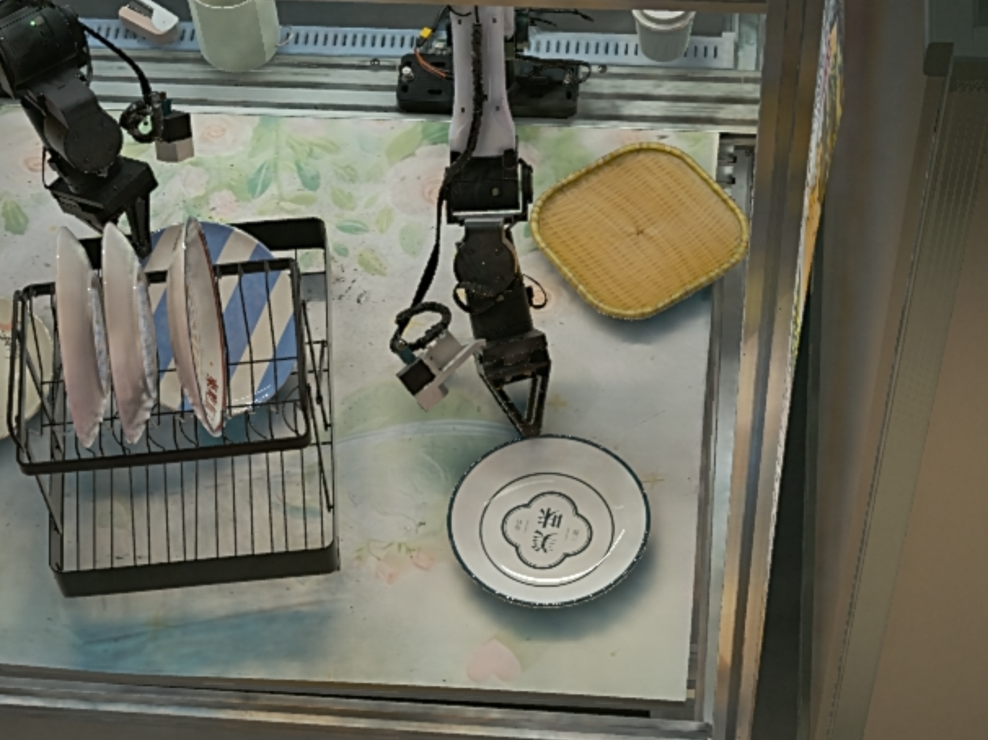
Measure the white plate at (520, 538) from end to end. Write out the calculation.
True span ≈ 20.0 cm
Opposite edges: (446, 520), (650, 520)
Apparent span = 650 − 446 = 204 px
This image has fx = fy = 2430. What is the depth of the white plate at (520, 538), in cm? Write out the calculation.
Depth = focal length × true span ÷ apparent span = 2430 × 20.0 ÷ 204 = 238.2 cm
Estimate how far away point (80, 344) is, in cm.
212.4
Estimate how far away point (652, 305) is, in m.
2.511
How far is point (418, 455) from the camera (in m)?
2.463
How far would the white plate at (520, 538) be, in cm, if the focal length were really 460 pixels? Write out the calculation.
Depth = focal length × true span ÷ apparent span = 460 × 20.0 ÷ 204 = 45.1 cm
